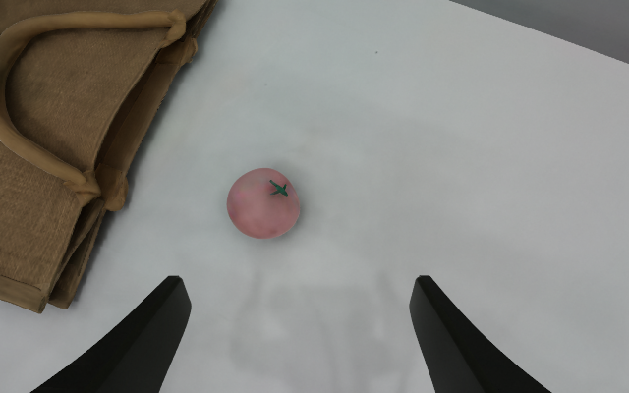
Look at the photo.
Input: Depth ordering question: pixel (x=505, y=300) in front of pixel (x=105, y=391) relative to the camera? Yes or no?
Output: no
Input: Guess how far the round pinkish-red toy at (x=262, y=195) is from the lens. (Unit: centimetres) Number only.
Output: 22.0
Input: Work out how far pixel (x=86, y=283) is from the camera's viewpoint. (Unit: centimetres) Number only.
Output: 25.6
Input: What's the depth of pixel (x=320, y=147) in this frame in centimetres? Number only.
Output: 29.1
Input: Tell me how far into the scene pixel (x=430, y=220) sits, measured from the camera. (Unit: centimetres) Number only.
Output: 27.0
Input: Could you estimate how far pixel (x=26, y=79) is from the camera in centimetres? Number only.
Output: 27.6
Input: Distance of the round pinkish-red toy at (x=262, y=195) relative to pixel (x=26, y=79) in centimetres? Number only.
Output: 27.5
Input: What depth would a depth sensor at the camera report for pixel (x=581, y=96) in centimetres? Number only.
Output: 30.5
